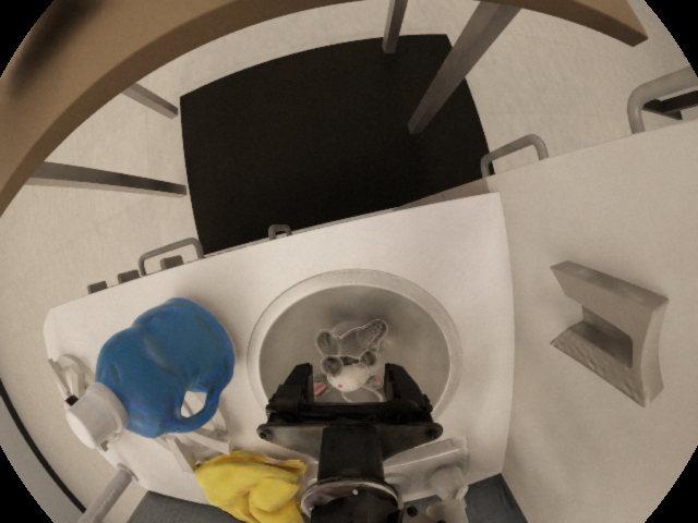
The blue detergent bottle at column 142, row 352 lies at roughly 100 millimetres from the camera.
Comparing the tap handle at column 443, row 481 and the point at column 115, row 92, the smaller distance from the camera belongs to the point at column 115, row 92.
In the comparison between the point at column 196, row 418 and the door handle at column 537, row 140, the closer to the camera is the point at column 196, row 418.
